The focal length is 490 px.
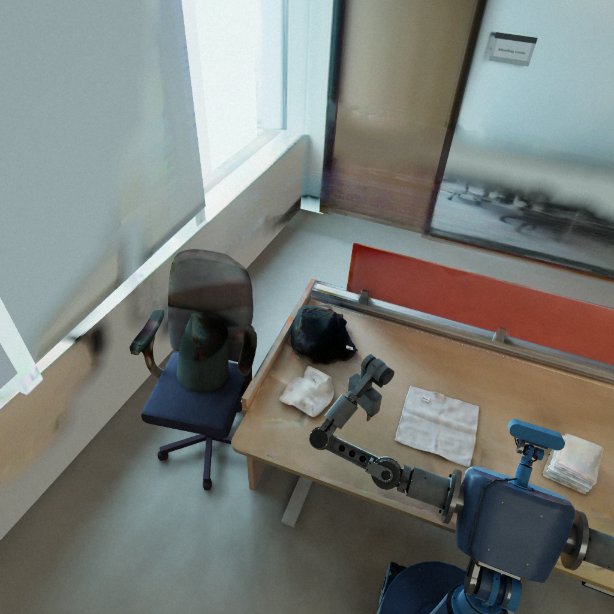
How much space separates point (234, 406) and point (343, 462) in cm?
64.1

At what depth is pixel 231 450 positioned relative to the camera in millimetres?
2753

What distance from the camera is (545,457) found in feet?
6.469

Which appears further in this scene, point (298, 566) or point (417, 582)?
point (298, 566)

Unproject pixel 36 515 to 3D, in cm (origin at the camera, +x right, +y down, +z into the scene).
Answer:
(-134.5, 103.5, 245.1)

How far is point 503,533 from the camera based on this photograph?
141.1cm

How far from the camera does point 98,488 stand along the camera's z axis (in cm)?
256.2

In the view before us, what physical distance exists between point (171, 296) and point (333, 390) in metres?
0.875

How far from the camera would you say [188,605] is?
7.189ft

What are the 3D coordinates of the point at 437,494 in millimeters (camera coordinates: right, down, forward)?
(396, 569, 1498)

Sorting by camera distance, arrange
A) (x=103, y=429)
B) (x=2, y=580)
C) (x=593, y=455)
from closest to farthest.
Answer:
(x=593, y=455), (x=2, y=580), (x=103, y=429)

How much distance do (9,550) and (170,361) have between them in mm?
1141

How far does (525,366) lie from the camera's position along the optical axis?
7.603 ft

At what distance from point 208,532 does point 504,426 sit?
1.490 metres

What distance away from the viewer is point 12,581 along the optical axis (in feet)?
7.327

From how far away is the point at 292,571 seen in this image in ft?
7.583

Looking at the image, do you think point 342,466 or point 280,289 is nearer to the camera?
point 342,466
